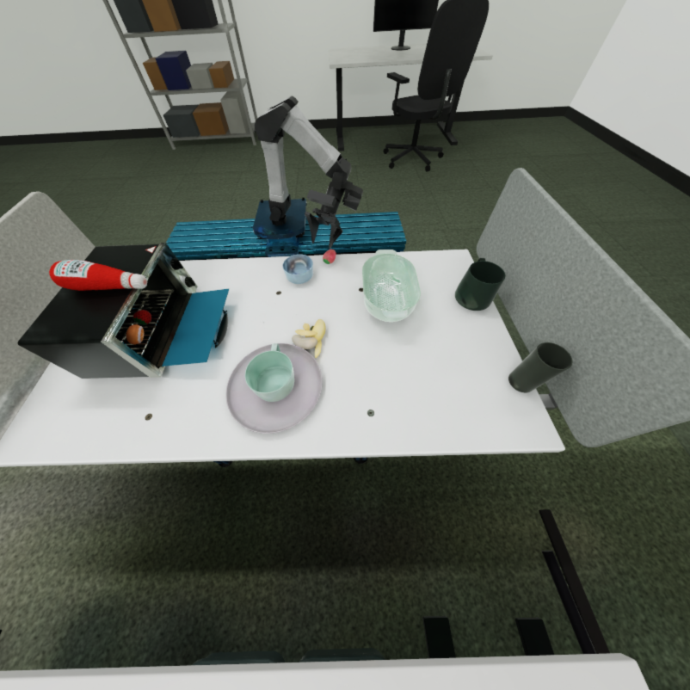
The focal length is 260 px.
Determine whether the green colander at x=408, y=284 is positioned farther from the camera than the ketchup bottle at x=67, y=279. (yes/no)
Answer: Yes
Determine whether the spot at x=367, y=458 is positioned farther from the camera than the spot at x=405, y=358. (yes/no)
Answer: Yes
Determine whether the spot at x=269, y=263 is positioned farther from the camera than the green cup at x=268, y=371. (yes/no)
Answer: Yes
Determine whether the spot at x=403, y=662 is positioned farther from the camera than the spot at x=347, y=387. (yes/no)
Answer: No
